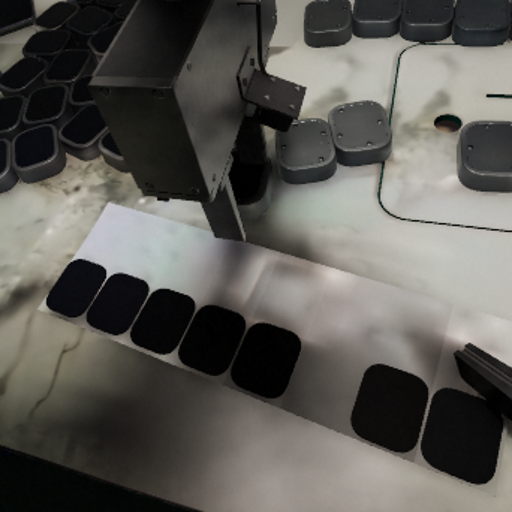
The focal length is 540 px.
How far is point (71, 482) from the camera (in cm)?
108.5
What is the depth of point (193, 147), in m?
0.260
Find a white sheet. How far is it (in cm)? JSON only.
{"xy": [385, 325], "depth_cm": 38.4}
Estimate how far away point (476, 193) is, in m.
0.436
